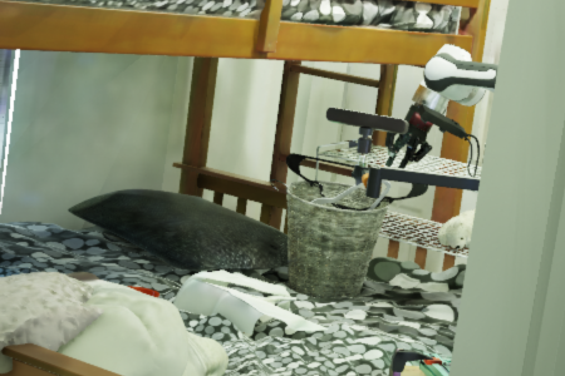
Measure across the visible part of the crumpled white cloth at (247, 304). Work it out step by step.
Real span: about 34.7 cm
Edges: (183, 285), (324, 327)
Span in the image = sqrt((324 - 183)^2 + (327 - 285)^2) = 147 px
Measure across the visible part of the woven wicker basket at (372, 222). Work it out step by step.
Real span: about 23.3 cm
Edges: (287, 233), (371, 255)
Span in the image = sqrt((371 - 287)^2 + (255 - 233)^2) = 87 px
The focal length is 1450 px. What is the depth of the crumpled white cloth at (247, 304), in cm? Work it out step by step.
Distance from the camera = focal length * real span / span in the image = 1450 * 34.7 / 147 = 342.3 cm
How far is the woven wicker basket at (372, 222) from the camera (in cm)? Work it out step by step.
Distance from the camera = focal length * real span / span in the image = 1450 * 23.3 / 87 = 388.3 cm
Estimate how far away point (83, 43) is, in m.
2.91
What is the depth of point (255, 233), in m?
4.05
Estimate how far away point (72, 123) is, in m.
4.47
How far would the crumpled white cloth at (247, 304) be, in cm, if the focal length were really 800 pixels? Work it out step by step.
Distance from the camera = focal length * real span / span in the image = 800 * 34.7 / 147 = 188.8 cm
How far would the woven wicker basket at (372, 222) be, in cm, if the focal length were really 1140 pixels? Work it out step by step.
Distance from the camera = focal length * real span / span in the image = 1140 * 23.3 / 87 = 305.3 cm
